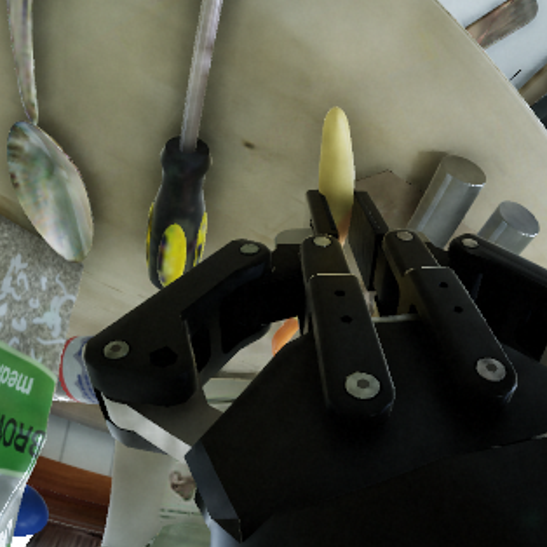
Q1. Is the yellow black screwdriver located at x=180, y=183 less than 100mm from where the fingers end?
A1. Yes

